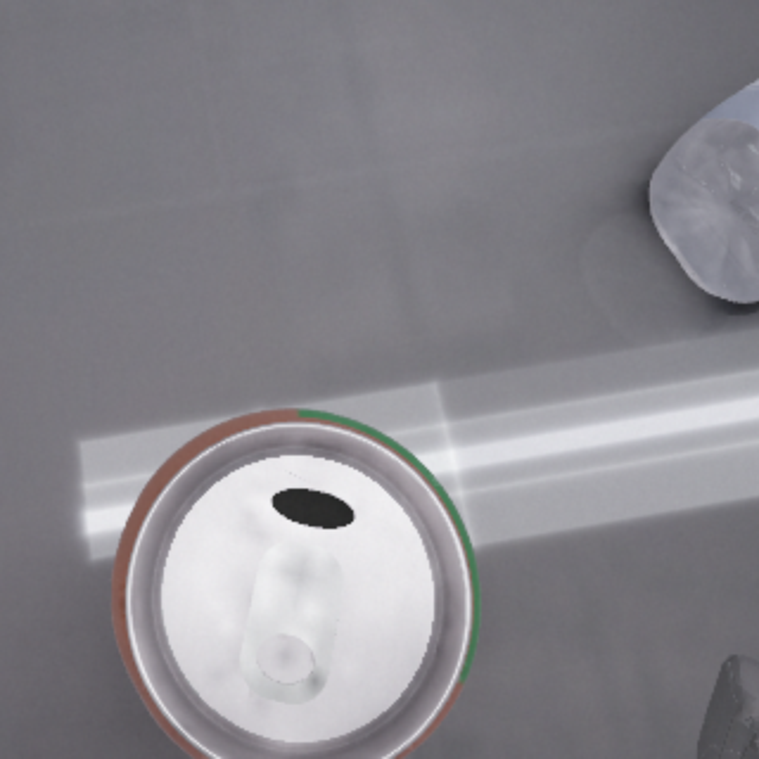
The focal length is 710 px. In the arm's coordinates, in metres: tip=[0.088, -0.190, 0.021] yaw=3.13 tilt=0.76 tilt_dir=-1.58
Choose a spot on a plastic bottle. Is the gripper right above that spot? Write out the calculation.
Plastic bottle: at (757, 219)
Spot straight below the gripper: (280, 620)
Offset right in the picture: about 0.148 m
Offset up in the picture: about 0.119 m
Picture right, in the arm's axes = (cos(yaw), sin(yaw)) = (cos(3.13), sin(3.13)) = (-1.000, 0.012)
Picture up, in the arm's axes = (-sin(yaw), cos(yaw)) = (-0.012, -1.000)
Move = offset right * picture right + offset up * picture up = 0.148 * (-1.000, 0.012) + 0.119 * (-0.012, -1.000) = (-0.149, -0.117) m
Target = tip + move = (0.088, -0.190) + (-0.149, -0.117) = (-0.061, -0.307) m
Length of the move = sqrt((-0.149)^2 + (-0.117)^2) = 0.189 m
Lined up (within 0.02 m)? 0.189 >= 0.02, so no
